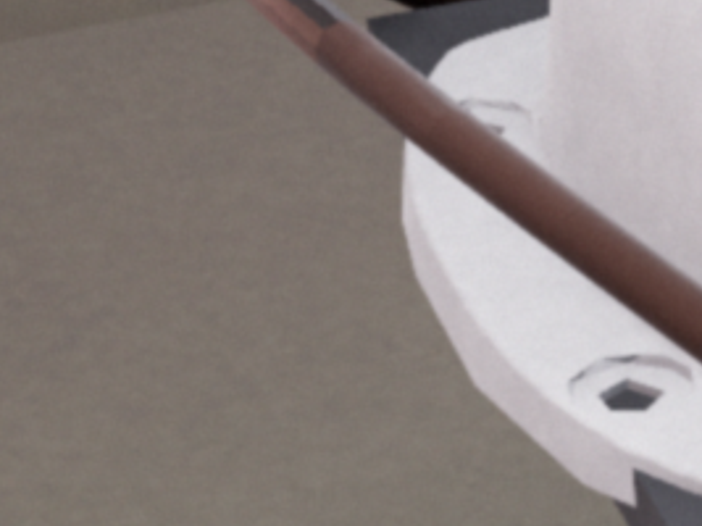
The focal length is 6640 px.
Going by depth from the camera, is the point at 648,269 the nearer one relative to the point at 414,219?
Yes

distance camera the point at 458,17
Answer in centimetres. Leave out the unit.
99

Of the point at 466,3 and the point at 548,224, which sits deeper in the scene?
point at 466,3

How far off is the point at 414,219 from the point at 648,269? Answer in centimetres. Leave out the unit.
13

